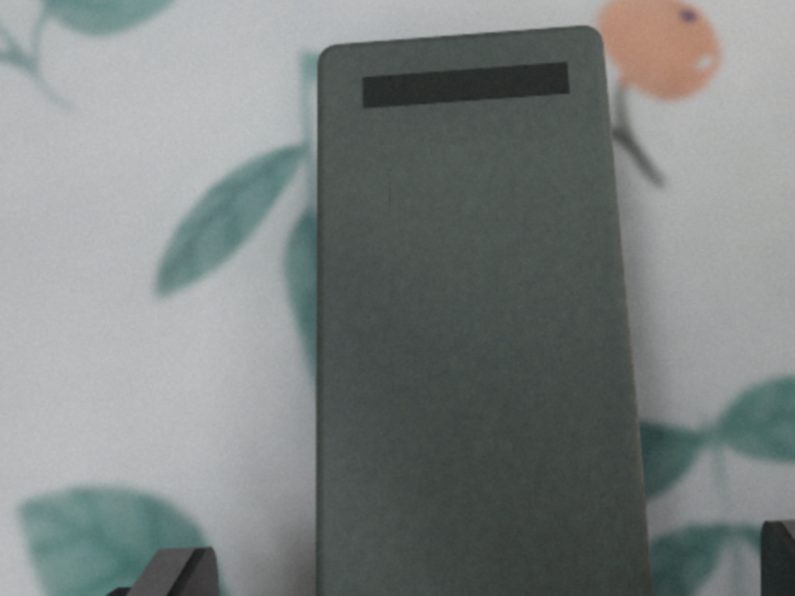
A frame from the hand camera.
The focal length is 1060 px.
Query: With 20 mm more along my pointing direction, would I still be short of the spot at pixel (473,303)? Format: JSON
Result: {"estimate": false}
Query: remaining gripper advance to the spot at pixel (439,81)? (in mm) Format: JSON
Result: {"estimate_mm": 25}
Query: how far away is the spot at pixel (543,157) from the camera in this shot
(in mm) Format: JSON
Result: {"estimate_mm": 161}
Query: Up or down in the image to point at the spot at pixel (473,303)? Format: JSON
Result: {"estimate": "up"}
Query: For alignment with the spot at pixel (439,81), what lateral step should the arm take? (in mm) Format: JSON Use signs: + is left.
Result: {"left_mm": 8}
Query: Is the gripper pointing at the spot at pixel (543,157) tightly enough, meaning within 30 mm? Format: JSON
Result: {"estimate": false}
